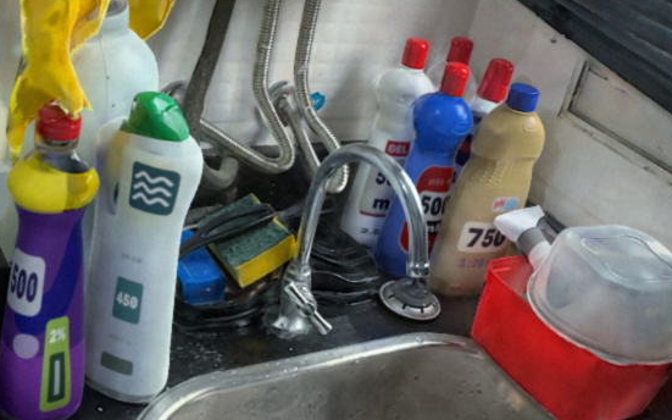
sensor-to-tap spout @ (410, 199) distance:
73.0cm
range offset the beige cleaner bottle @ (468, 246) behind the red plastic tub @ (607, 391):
17.6cm
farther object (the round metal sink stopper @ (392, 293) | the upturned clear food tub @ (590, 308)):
the round metal sink stopper
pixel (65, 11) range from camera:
60.5cm
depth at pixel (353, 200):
105.8cm
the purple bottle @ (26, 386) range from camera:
66.8cm
